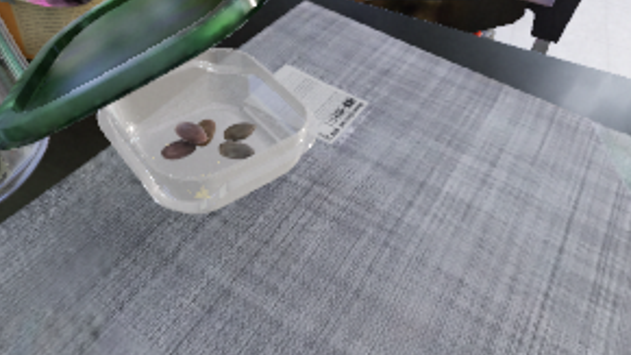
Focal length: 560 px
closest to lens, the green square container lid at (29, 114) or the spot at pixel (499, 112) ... the green square container lid at (29, 114)
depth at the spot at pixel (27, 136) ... 15.0cm
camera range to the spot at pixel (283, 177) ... 29.1cm
